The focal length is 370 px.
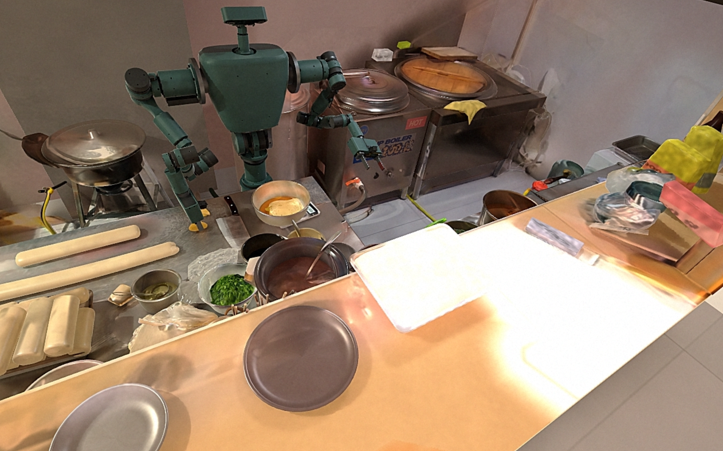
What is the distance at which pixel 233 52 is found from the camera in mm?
1406

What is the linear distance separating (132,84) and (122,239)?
532 mm

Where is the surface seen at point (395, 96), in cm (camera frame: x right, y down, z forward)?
(21.8, -83.3, 239.0)

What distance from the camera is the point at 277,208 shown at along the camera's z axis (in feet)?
4.694

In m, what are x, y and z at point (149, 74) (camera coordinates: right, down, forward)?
(-0.755, -0.538, 1.320)

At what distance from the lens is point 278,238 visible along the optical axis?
1.285m

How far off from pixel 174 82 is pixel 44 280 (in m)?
0.770

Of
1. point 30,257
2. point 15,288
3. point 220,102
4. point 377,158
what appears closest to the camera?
point 15,288

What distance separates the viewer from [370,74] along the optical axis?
2567mm

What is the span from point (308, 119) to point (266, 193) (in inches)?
23.24

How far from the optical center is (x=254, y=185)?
1.791 metres

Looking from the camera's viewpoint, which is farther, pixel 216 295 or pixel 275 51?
pixel 275 51

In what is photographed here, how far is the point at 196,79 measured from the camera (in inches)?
53.51

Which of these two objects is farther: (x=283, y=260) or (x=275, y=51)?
(x=275, y=51)

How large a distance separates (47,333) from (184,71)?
95.6cm

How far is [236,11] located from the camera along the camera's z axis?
4.200 feet

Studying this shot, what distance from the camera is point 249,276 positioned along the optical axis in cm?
104.3
